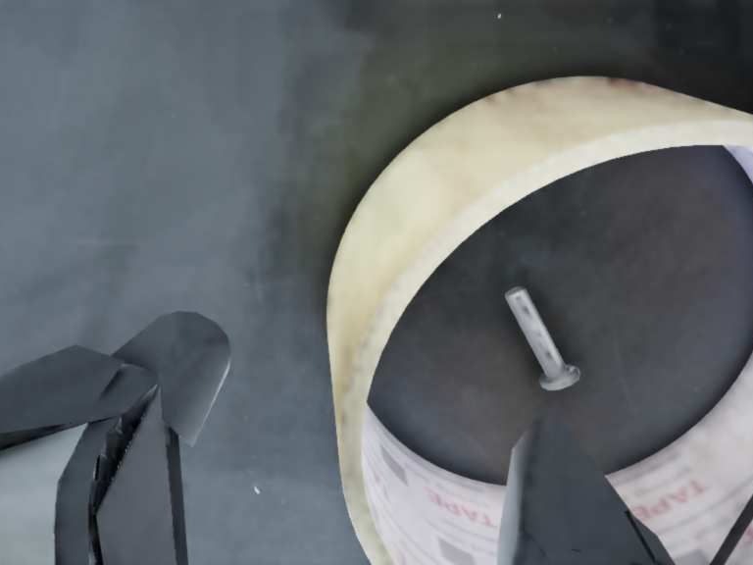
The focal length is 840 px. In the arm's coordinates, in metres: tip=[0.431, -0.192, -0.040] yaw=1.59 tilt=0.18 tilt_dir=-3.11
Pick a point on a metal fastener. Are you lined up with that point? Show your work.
Metal fastener: pixel (555, 367)
Where the gripper would land: (354, 445)
Error right in the image ≈ 0.041 m
Error up in the image ≈ -0.010 m, after correcting for the viewing angle (in raw pixels, the point is above the landing spot)
Image right, in the arm's axes = (cos(yaw), sin(yaw)) = (cos(1.59), sin(1.59)) = (-0.019, 1.000)
Image up, in the arm's axes = (-sin(yaw), cos(yaw)) = (-1.000, -0.019)
Move = error right · image right + error up · image up = 0.041 · (-0.019, 1.000) + (-0.010) · (-1.000, -0.019) = (0.009, 0.041) m
New position = tip + move = (0.431, -0.192) + (0.009, 0.041) = (0.440, -0.151) m
Length of the move = √(0.009² + 0.041²) = 0.042 m
Lined up (within 0.02 m)? 0.042 ≥ 0.02, so no
